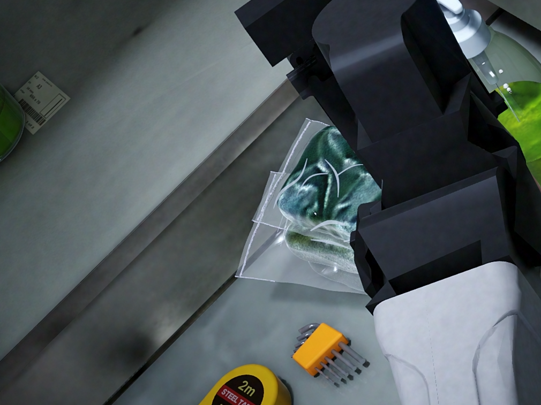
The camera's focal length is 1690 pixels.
Along the viewing direction, how far away is the point at [499, 249]?

Approx. 0.696 metres

How far off is the point at [302, 74] from whoever took this picture?

Approx. 0.863 metres

Do you think the point at [490, 334] or the point at [157, 67] is closer to the camera?

The point at [490, 334]

Where along the depth axis is the point at [231, 161], counting from the camera?

Approx. 1.153 metres

Which of the point at [407, 197] and the point at [22, 54] is the camera farther from?

The point at [22, 54]

What's the 3D distance the point at [407, 197] to the point at [302, 74]?

Approx. 0.122 metres

Using depth, how far is the point at [499, 249] from the point at [22, 54]?

Approx. 0.718 metres

dist the point at [490, 334] to the point at [231, 161]?

Approx. 0.498 metres

